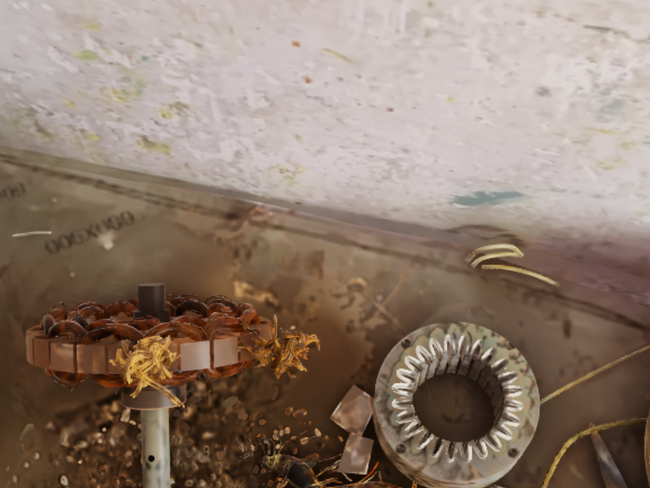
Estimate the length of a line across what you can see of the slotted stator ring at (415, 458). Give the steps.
Physical size ≈ 9.3 cm
Opposite edges: (374, 406), (539, 406)
Apparent size = 539 - 374 = 165 px
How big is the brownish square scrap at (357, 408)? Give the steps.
Physical size ≈ 2.5 cm
Opposite edges: (344, 429), (367, 394)
Apparent size = √((367 - 344)² + (429 - 394)²) = 42 px
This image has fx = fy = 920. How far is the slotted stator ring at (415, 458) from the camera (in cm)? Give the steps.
Depth = focal length × physical size / apparent size = 920 × 9.3 / 165 = 51.9 cm
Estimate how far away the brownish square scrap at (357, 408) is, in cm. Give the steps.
Depth = focal length × physical size / apparent size = 920 × 2.5 / 42 = 54.8 cm
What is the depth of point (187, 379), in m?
0.451
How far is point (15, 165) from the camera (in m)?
0.610
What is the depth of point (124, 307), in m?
0.527
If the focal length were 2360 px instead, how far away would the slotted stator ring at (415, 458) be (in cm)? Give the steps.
Depth = focal length × physical size / apparent size = 2360 × 9.3 / 165 = 133.0 cm
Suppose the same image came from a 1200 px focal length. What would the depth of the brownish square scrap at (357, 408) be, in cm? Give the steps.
Depth = focal length × physical size / apparent size = 1200 × 2.5 / 42 = 71.4 cm
